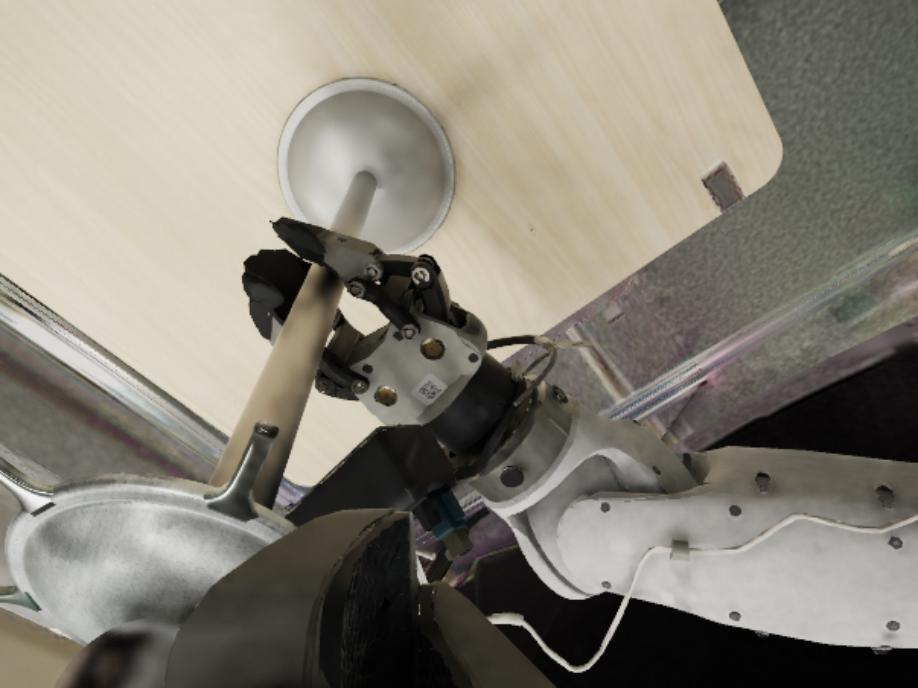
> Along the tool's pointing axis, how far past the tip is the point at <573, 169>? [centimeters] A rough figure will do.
Roughly 39 cm ahead of the tips.
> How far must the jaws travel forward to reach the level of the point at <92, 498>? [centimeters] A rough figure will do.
1 cm or so.
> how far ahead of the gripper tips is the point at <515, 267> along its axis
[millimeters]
416 mm.
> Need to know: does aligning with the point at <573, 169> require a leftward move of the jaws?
no
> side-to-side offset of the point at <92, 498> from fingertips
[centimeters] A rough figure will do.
7 cm to the left to line up with the point at <92, 498>.
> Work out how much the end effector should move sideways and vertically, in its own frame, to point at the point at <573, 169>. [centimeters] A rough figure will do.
To line the gripper up with the point at <573, 169> in its own frame, it should move 11 cm to the right and 12 cm up.
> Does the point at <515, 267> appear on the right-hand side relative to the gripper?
yes
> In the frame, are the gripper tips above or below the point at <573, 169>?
The gripper tips appear below the point at <573, 169> in the frame.
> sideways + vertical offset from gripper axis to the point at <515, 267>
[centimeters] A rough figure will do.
The sideways and vertical offset from the gripper's axis to the point at <515, 267> is 7 cm to the right and 4 cm up.
